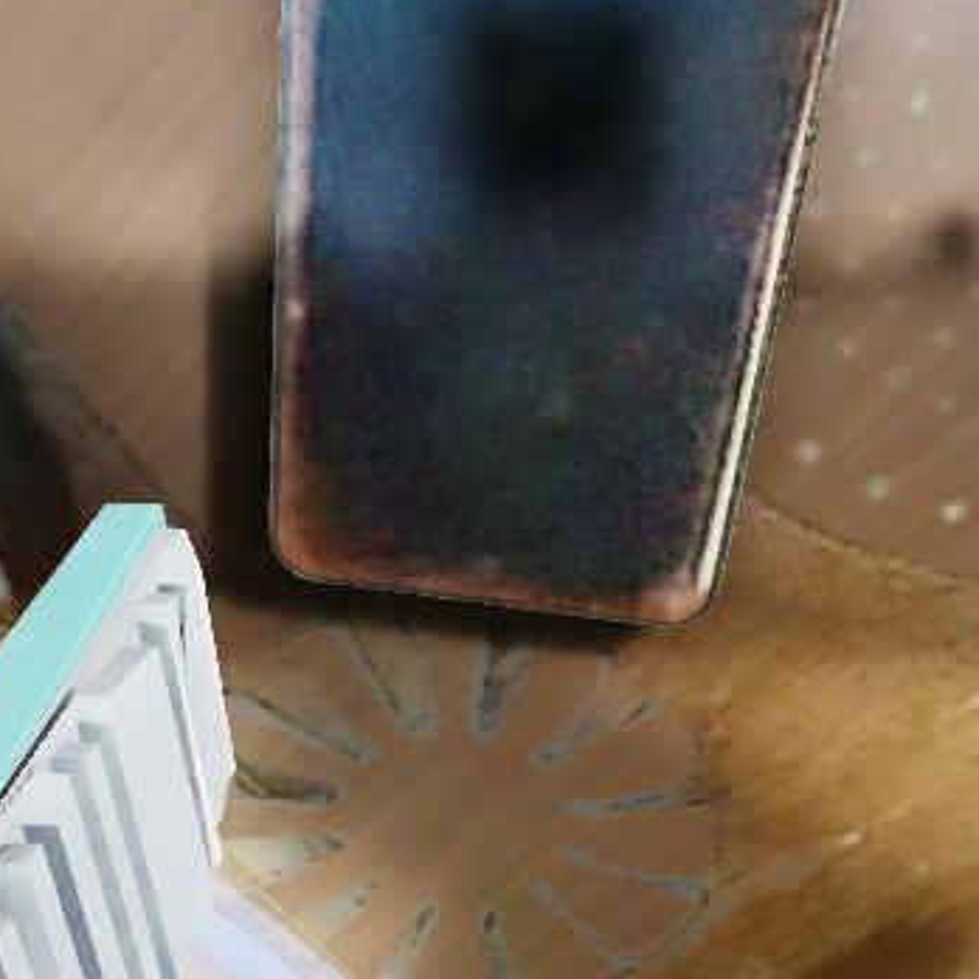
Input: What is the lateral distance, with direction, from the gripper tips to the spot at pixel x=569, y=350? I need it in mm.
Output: Left 22 millimetres
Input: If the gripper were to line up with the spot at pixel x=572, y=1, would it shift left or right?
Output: Left
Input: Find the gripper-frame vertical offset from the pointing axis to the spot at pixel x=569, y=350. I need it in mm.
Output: Down 28 millimetres
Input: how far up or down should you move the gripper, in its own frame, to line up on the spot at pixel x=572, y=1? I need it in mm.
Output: Up 23 millimetres
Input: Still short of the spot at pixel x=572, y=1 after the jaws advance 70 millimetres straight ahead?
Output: Yes
